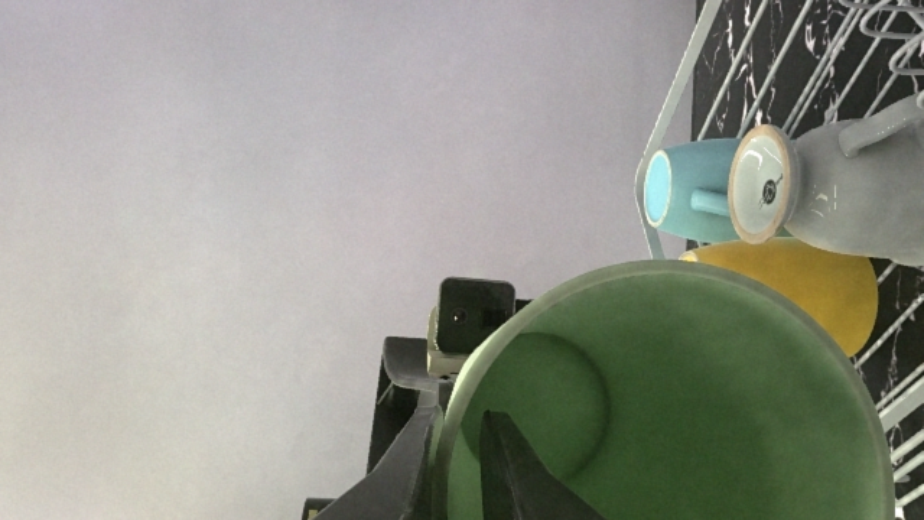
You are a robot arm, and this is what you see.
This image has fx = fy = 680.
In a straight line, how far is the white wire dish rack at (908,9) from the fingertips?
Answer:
37.6 centimeters.
